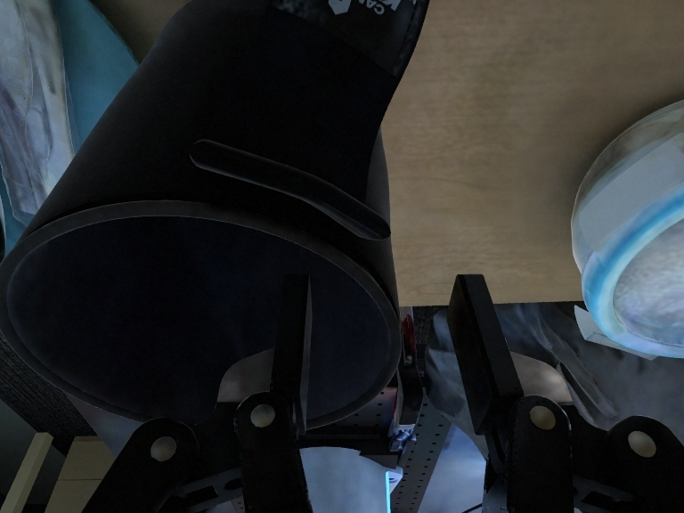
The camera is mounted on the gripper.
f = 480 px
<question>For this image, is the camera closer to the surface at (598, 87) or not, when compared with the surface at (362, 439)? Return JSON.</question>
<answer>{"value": true}</answer>
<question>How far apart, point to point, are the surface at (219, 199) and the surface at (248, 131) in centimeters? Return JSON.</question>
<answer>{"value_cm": 1.9}</answer>
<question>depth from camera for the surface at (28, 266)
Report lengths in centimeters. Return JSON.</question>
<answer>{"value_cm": 12.2}</answer>
